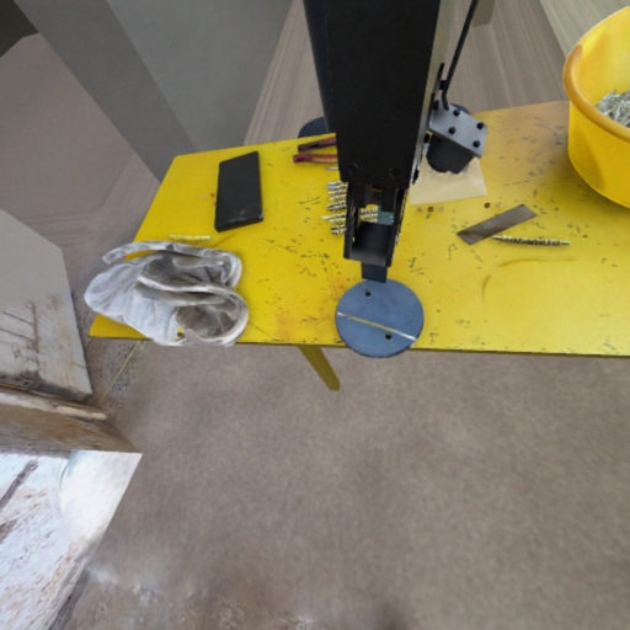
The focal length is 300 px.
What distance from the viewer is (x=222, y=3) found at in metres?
1.215

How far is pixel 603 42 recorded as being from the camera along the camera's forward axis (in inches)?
12.15

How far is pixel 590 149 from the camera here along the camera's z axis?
0.924 ft

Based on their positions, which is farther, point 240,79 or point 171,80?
point 240,79

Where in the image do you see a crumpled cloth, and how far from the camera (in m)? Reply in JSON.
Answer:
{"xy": [176, 313], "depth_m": 0.351}

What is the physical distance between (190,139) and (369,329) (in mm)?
1093

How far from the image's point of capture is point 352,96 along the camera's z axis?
0.129m

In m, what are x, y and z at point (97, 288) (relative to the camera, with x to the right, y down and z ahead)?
(-0.277, -0.034, 0.377)

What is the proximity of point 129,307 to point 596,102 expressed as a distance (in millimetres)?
592

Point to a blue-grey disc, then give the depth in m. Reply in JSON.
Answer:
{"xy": [369, 341], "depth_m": 0.288}

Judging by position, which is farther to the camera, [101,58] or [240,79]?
[240,79]

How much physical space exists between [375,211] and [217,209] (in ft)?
0.737

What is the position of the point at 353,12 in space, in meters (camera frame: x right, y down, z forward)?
(0.014, -0.107, 0.104)

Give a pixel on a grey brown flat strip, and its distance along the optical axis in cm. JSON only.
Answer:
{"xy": [468, 233], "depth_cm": 32.2}

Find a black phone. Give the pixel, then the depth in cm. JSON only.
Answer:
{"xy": [243, 185], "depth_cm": 43.7}

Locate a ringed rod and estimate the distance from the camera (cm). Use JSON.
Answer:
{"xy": [524, 241], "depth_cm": 30.0}

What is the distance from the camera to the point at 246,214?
0.406 m

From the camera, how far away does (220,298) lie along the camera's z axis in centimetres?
35.6

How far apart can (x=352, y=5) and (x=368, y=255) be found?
0.419ft

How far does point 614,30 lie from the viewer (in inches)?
12.05

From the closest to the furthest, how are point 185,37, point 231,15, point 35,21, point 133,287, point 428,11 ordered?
point 428,11 < point 133,287 < point 35,21 < point 185,37 < point 231,15

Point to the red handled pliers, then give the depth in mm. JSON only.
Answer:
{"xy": [327, 156], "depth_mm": 417}

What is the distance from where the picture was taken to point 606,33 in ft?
1.000
